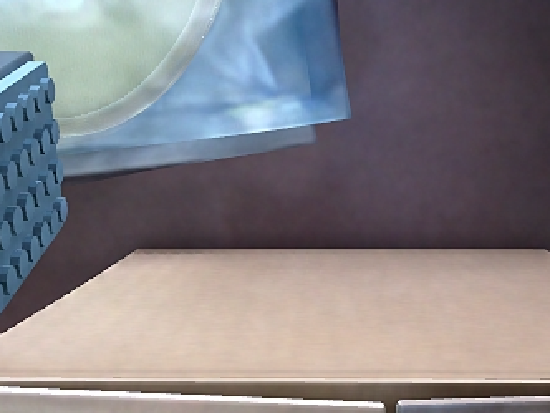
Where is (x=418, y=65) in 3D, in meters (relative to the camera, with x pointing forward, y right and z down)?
(0.343, 0.059, -0.058)

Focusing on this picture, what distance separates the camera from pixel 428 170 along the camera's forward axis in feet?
1.14

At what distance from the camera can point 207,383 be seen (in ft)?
0.50

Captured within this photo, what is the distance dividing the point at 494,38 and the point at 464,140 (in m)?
0.04

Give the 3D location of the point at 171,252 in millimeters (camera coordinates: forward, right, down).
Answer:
(339, -42, 19)

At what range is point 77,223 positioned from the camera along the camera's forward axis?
13.90 inches

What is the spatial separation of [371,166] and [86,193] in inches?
4.72

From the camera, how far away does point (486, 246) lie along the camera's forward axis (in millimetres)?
348

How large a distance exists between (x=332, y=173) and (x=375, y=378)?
19.9 cm

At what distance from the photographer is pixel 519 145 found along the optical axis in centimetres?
34.4

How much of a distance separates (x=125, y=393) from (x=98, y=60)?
0.20 metres

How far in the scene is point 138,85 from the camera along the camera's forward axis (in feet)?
1.04

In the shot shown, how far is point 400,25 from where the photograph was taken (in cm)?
34.3

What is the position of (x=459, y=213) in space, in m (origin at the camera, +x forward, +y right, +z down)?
(0.347, 0.077, 0.003)

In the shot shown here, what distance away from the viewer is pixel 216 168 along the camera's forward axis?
1.146ft

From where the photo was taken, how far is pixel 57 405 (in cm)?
14.8

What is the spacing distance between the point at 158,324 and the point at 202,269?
91mm

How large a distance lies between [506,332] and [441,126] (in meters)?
0.17
